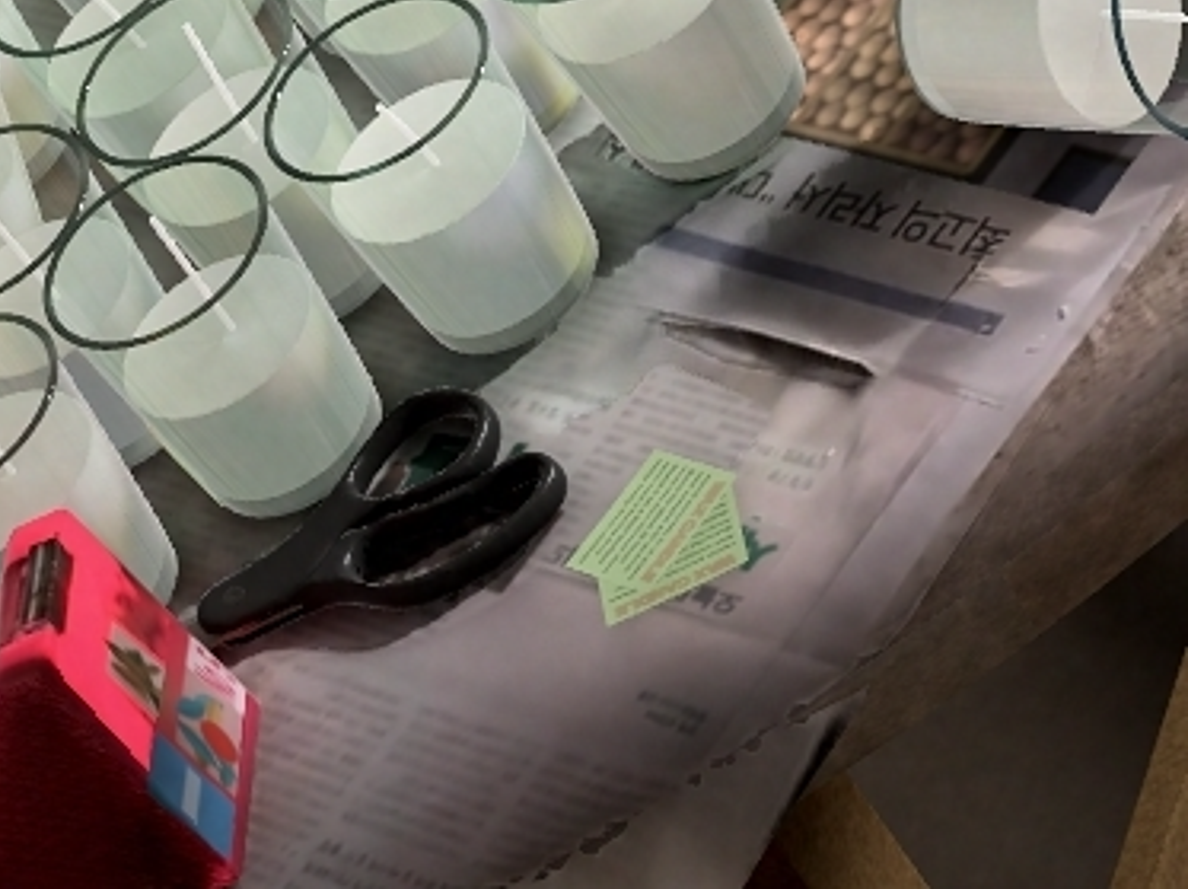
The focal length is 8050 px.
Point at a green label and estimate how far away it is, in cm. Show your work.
Location: (638, 514)
Endpoints: (606, 579), (697, 462)
Apparent size = √((697 - 606)² + (579 - 462)²) = 148 px
True size ≈ 4.2 cm
Depth = focal length · true size / apparent size = 8050 · 4.2 / 148 = 228.4 cm
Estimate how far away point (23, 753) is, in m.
2.107
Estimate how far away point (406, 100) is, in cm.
223.9
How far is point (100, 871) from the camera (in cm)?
213.6
